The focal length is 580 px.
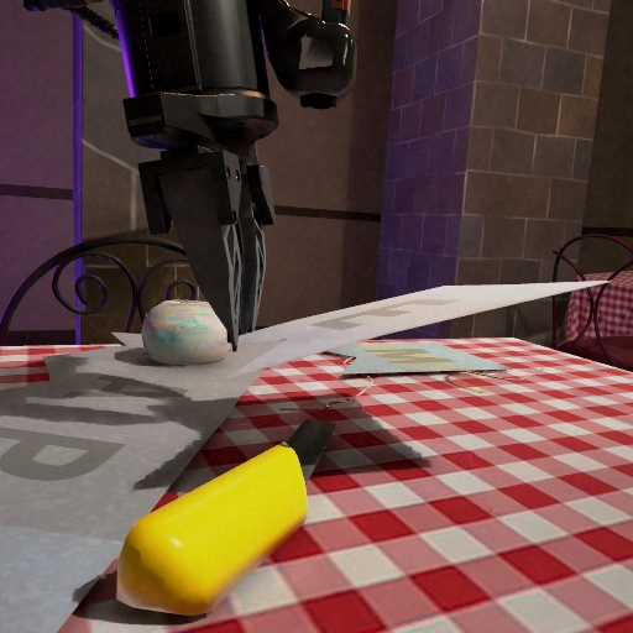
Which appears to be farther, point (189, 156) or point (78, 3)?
point (78, 3)

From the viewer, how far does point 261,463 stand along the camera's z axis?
0.204 meters

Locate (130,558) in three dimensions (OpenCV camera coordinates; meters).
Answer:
(-0.049, 0.064, 0.154)

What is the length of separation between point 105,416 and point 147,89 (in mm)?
165

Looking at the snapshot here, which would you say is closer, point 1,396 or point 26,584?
point 26,584

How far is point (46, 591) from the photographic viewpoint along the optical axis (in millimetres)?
160

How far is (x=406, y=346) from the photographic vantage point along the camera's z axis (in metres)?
0.549

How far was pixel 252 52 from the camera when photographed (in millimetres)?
271

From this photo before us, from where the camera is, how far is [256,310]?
12.79 inches

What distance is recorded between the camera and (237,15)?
26.3cm

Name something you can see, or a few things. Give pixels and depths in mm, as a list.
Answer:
- pale grey pennant [417, 310]: 268 mm
- black iron chair [135, 239]: 776 mm

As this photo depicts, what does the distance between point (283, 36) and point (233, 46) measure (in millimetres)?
24

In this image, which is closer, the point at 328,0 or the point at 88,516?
the point at 88,516

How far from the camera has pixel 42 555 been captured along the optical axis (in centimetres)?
17.5

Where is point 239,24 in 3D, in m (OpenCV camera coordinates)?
(-0.035, -0.133, 0.264)

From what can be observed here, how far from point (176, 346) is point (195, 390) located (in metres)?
0.057

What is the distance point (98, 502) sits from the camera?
20.9cm

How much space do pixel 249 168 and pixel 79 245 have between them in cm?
51.9
